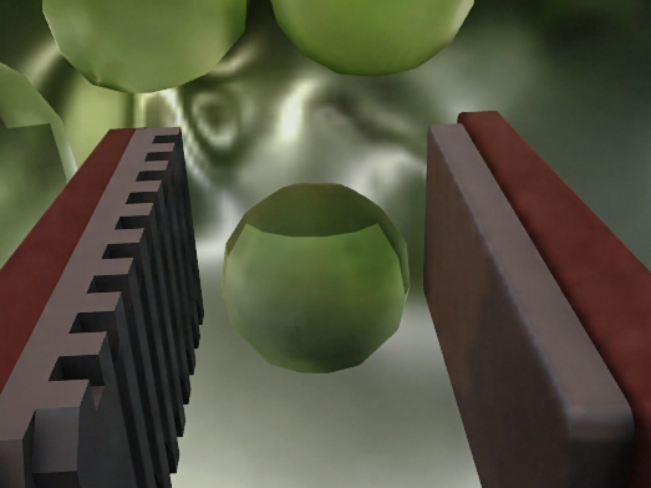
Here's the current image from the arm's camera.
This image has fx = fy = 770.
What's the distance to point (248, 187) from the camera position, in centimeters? Around 8.7 centimeters.
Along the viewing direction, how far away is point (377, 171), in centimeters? Around 8.6 centimeters.
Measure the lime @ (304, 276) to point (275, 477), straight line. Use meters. Around 0.024 meters.
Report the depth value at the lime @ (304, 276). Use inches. Around 3.0 inches.
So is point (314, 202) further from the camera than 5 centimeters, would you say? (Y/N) Y.
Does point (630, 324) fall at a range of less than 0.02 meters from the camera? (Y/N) N.
